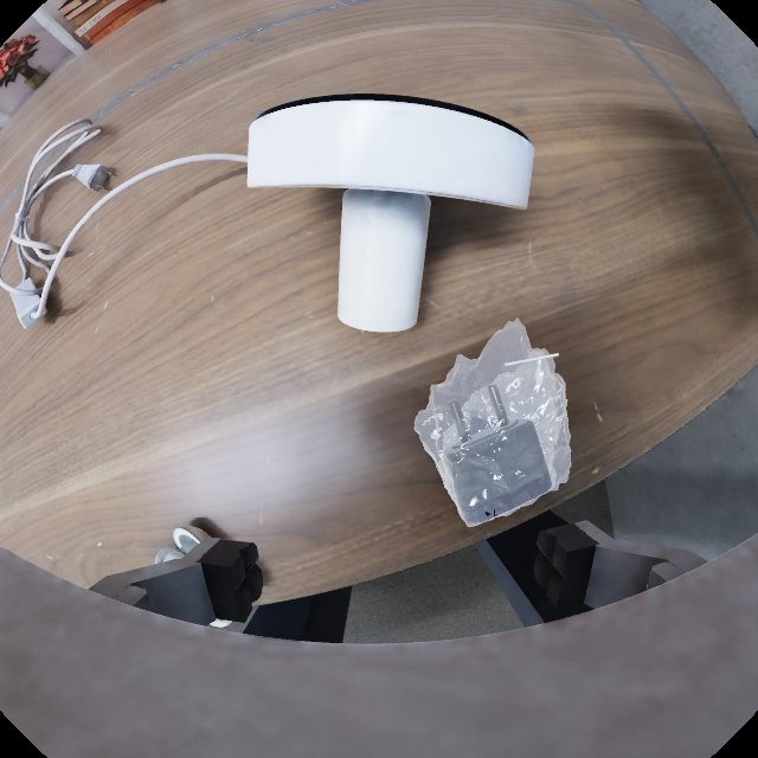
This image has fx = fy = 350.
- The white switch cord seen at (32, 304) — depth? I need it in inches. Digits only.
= 6.4
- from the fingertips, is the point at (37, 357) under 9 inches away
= no
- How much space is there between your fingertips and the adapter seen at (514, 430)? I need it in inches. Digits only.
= 3.0
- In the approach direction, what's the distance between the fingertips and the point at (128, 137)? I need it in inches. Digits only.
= 4.3
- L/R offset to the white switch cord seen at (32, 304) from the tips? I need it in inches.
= left by 10.5
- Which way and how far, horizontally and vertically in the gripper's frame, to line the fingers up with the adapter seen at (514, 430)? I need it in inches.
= right by 1.9, up by 1.1
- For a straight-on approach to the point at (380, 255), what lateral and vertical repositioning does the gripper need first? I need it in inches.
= left by 0.2, up by 3.9
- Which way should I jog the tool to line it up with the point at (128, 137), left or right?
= left
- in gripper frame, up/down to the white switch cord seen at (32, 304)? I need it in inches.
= up by 4.2
